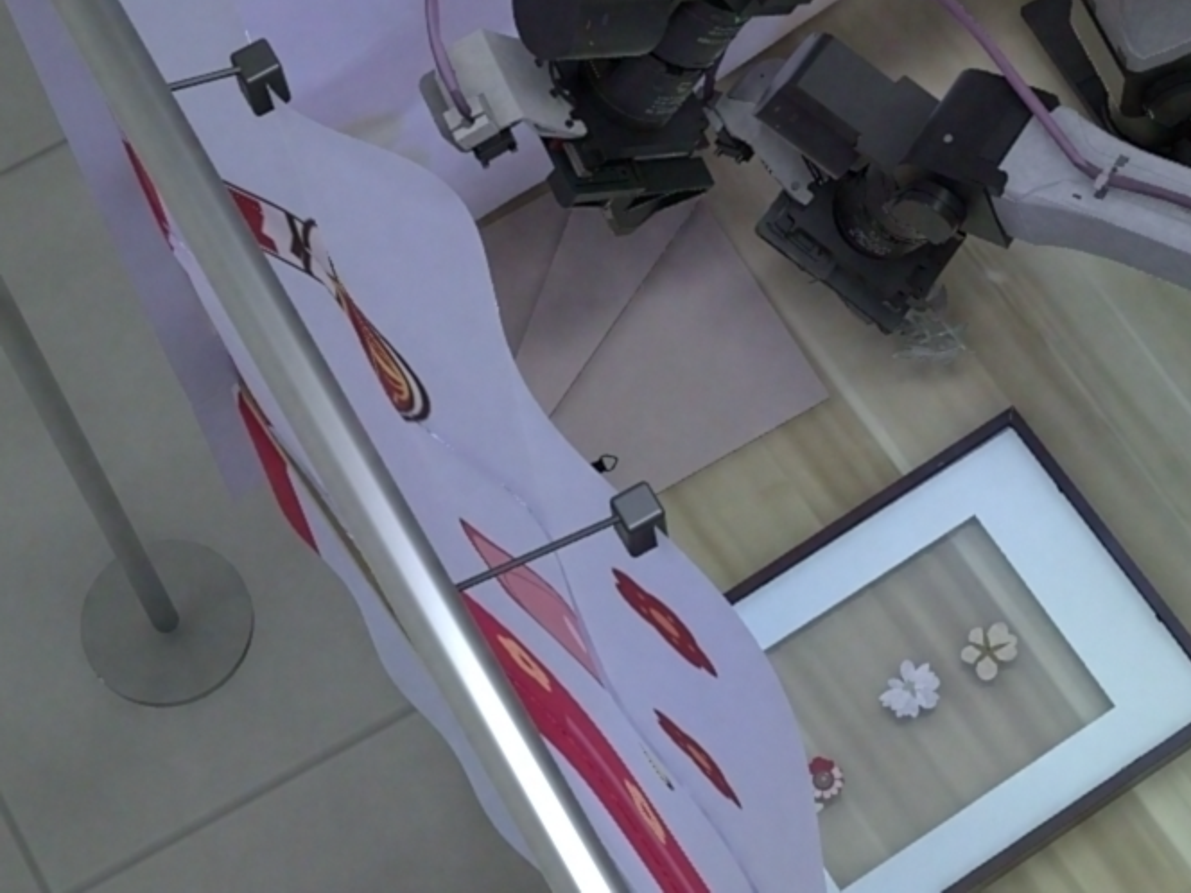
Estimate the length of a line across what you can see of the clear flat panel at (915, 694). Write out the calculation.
True size ≈ 15.9 cm
Opposite edges: (821, 758), (1044, 609)
Apparent size = √((1044 - 821)² + (758 - 609)²) = 268 px
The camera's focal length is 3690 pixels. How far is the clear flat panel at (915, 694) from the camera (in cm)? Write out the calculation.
Depth = focal length · true size / apparent size = 3690 · 15.9 / 268 = 218.9 cm
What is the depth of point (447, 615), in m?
1.118
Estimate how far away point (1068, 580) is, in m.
2.176
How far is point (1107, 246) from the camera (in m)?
1.901
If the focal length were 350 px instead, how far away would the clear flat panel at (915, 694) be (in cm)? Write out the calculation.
Depth = focal length · true size / apparent size = 350 · 15.9 / 268 = 20.8 cm
